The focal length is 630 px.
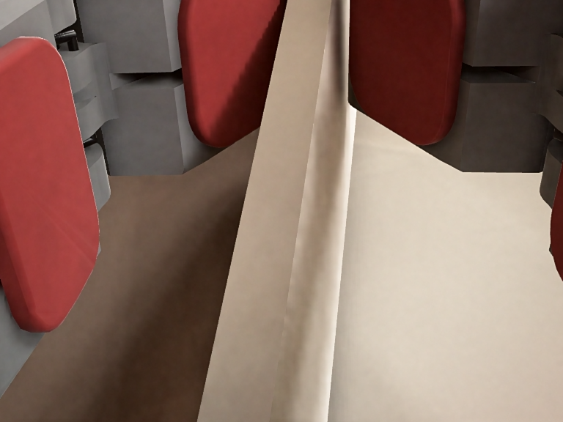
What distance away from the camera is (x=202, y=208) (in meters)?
0.143

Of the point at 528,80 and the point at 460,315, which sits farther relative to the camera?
the point at 460,315

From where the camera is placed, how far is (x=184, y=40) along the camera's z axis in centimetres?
9.9

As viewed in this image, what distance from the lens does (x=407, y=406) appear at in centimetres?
13.3

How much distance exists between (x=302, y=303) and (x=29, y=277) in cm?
3.8

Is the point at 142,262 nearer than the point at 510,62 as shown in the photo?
No

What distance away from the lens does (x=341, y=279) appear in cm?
15.7

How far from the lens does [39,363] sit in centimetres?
12.5

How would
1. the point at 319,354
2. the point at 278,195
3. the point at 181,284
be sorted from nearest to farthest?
the point at 278,195, the point at 319,354, the point at 181,284

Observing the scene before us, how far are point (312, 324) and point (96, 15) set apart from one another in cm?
5.8

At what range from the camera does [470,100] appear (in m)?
0.100

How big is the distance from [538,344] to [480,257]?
0.085 feet

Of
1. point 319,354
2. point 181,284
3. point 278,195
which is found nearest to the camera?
point 278,195

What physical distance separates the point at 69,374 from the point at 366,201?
8.9cm

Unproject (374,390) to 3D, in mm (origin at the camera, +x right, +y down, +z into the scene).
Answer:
(20, 39, 136)

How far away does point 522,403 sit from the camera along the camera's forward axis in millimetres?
131

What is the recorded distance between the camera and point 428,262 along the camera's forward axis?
157mm

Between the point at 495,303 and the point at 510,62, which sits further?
the point at 495,303

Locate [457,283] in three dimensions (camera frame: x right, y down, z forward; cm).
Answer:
(4.3, 1.8, 15.2)

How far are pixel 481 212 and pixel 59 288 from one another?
0.401 ft

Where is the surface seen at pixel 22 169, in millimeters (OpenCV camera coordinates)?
(-26, -4, 63)

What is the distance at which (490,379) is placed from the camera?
0.443 feet

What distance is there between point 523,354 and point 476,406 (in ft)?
0.055
